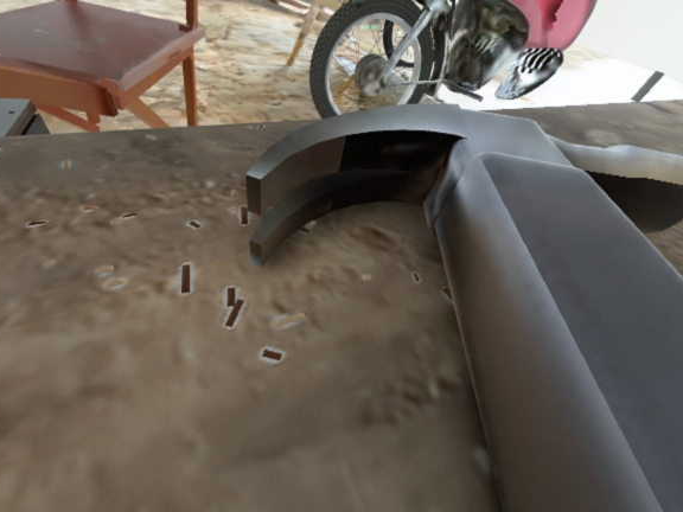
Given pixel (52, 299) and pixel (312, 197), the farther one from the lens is pixel (312, 197).
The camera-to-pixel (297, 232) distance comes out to 8 centimetres.
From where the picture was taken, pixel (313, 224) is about 9 centimetres away.
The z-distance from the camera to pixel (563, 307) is 5 centimetres.
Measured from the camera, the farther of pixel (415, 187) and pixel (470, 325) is pixel (415, 187).
